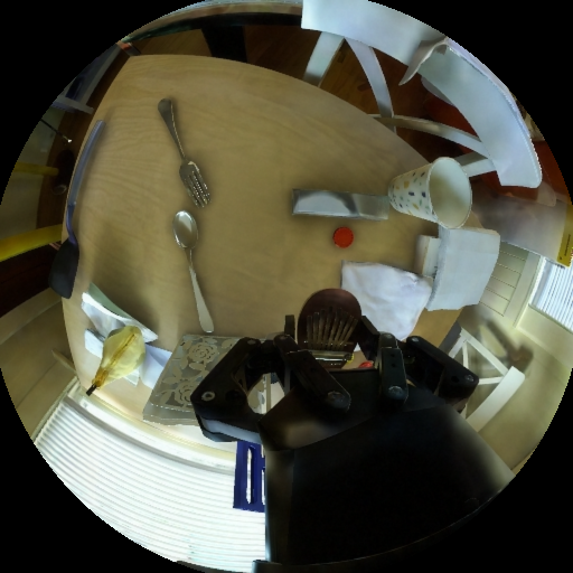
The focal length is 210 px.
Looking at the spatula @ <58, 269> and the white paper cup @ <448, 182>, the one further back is the spatula.
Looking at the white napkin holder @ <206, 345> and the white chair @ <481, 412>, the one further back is the white chair.
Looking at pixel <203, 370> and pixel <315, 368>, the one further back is pixel <203, 370>.
